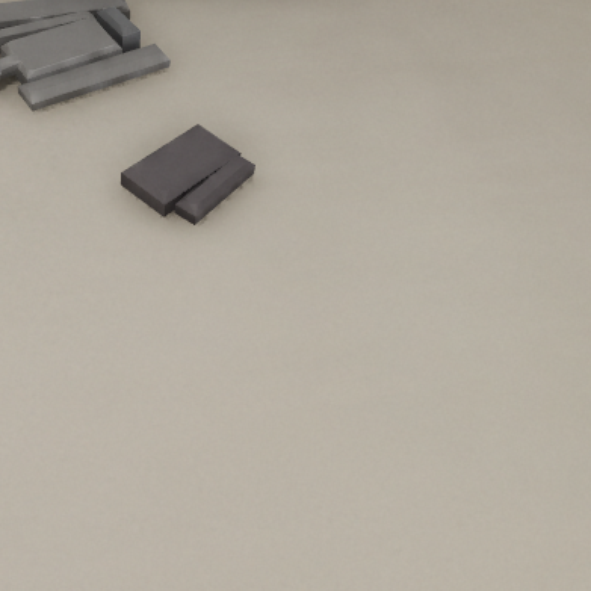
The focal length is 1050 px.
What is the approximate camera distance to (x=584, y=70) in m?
0.252

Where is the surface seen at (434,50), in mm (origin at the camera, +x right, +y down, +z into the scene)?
(33, -58, 249)

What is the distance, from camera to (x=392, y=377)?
0.185 metres

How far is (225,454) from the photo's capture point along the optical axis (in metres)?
0.170

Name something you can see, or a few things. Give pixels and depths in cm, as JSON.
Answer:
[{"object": "dark grey toy", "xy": [77, 55], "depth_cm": 22.2}, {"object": "dark grey blocks", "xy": [188, 183], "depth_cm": 20.2}]

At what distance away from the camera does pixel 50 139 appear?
0.212 metres

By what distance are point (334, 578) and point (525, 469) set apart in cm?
3.9

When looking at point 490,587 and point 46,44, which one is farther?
point 46,44

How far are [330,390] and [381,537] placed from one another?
2.8 cm

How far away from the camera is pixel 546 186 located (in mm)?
223

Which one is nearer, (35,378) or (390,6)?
(35,378)

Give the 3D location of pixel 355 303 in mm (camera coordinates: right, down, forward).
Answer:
(11, 1, 195)

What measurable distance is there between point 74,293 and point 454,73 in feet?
0.356

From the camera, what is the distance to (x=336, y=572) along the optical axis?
0.160 meters

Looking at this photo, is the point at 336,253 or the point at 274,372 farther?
the point at 336,253

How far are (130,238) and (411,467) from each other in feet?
0.222

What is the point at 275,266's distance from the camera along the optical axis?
0.198m

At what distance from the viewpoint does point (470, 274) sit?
8.01 inches
